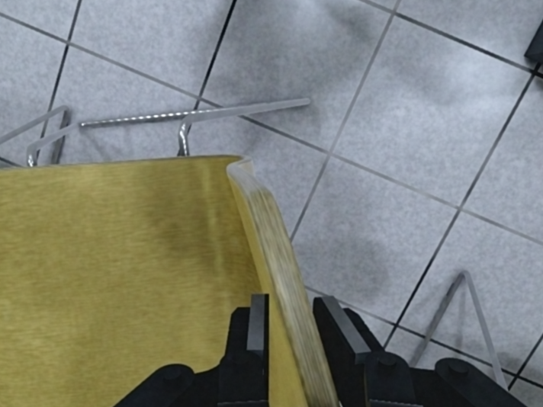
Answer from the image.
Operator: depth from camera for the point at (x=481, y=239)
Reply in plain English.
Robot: 37.1 inches, roughly.
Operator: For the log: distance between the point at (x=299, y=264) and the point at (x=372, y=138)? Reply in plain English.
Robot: The distance is about 12.6 inches.
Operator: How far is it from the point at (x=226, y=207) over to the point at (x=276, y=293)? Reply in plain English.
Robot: Straight line: 15.5 inches.
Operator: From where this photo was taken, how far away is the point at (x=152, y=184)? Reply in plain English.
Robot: Around 20.3 inches.
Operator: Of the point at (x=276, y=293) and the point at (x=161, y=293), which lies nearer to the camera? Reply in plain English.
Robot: The closer one is the point at (x=276, y=293).
